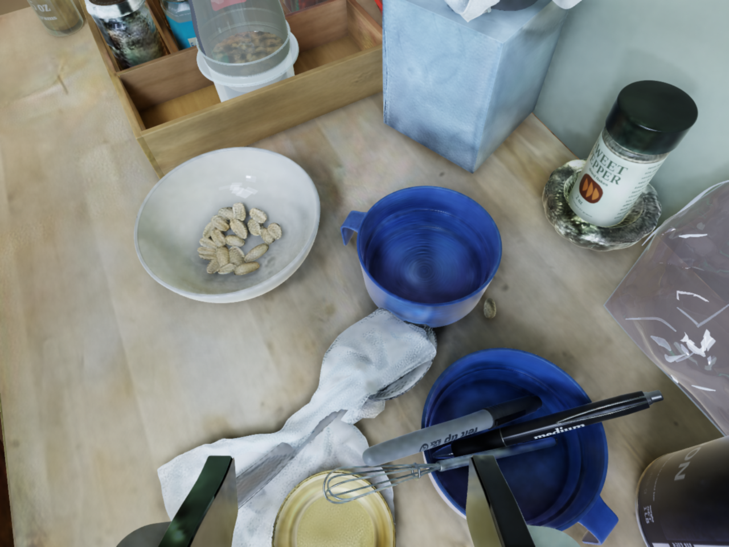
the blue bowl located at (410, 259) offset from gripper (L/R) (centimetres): right 4.2
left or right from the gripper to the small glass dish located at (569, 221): right
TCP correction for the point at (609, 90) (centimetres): right 20.9, up 15.7
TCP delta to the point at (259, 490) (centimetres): left 6.4, down 11.1, forward 13.2
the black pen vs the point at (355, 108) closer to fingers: black pen
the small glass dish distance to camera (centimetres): 37.3
